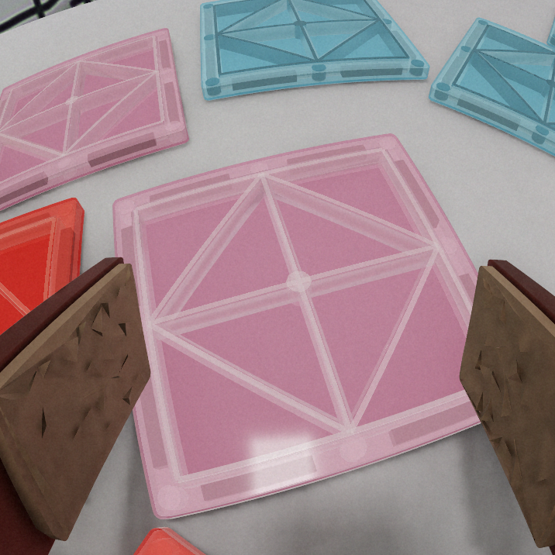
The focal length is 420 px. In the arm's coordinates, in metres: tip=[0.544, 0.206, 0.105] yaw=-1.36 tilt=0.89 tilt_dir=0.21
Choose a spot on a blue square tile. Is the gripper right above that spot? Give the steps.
Blue square tile: at (284, 48)
Going straight down, the gripper lands at: (305, 342)
Offset right in the picture ≈ -0.008 m
Offset up in the picture ≈ 0.105 m
Picture right, in the arm's axes = (cos(yaw), sin(yaw)) = (cos(-1.36), sin(-1.36)) = (0.209, -0.978)
Picture up, in the arm's axes = (-sin(yaw), cos(yaw)) = (0.978, 0.209)
Move = offset right · picture right + offset up · picture up = -0.008 · (0.209, -0.978) + 0.105 · (0.978, 0.209) = (0.101, 0.030) m
New position = tip + move = (0.544, 0.206) + (0.101, 0.030) = (0.645, 0.236) m
Distance to move = √(0.101² + 0.030²) = 0.105 m
Lined up (within 0.02 m)? 0.105 ≥ 0.02, so no
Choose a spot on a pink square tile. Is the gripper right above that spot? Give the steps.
Pink square tile: at (91, 133)
Going straight down, the gripper lands at: (305, 342)
Offset right in the picture ≈ -0.064 m
Offset up in the picture ≈ 0.066 m
Picture right, in the arm's axes = (cos(yaw), sin(yaw)) = (cos(-1.36), sin(-1.36)) = (0.209, -0.978)
Picture up, in the arm's axes = (-sin(yaw), cos(yaw)) = (0.978, 0.209)
Move = offset right · picture right + offset up · picture up = -0.064 · (0.209, -0.978) + 0.066 · (0.978, 0.209) = (0.051, 0.076) m
New position = tip + move = (0.544, 0.206) + (0.051, 0.076) = (0.595, 0.282) m
Distance to move = √(0.051² + 0.076²) = 0.092 m
Lined up (within 0.02 m)? 0.092 ≥ 0.02, so no
